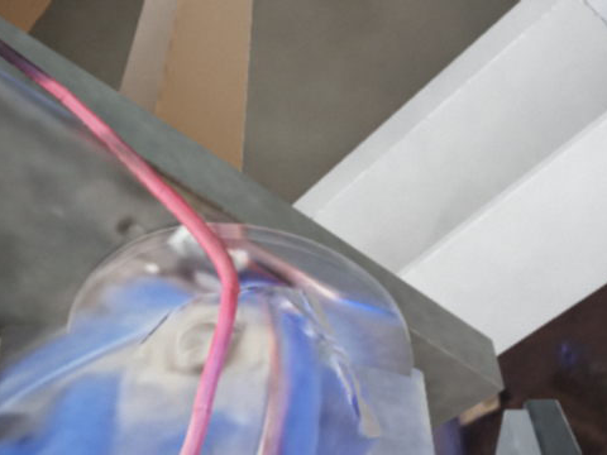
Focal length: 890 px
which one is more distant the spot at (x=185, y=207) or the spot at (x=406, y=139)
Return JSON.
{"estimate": "spot at (x=406, y=139)"}
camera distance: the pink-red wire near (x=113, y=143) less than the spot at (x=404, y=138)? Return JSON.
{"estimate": true}
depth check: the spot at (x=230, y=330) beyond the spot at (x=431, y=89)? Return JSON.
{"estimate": false}
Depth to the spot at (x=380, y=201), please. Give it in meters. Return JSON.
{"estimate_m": 1.50}
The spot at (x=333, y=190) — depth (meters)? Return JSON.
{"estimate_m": 1.51}
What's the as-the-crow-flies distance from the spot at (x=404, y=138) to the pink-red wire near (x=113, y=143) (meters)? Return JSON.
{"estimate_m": 1.20}
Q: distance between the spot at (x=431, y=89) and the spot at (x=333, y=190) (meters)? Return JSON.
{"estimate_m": 0.24}
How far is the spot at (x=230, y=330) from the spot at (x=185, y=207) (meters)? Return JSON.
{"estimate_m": 0.04}
